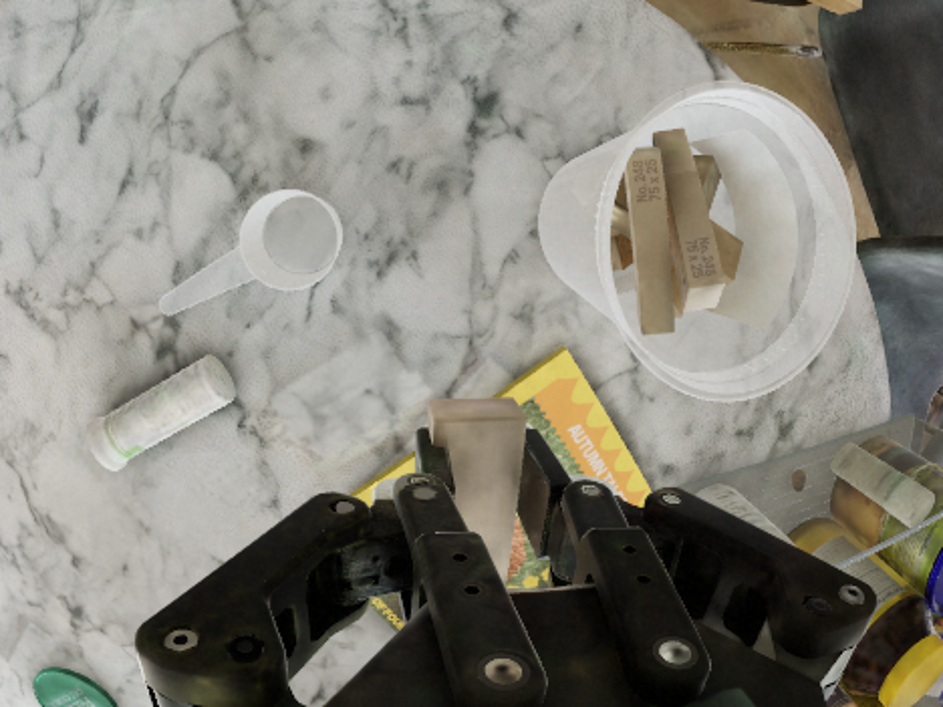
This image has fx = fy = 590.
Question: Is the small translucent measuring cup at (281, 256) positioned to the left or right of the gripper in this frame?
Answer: left

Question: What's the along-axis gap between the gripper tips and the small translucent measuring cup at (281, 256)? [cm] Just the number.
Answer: 15.9

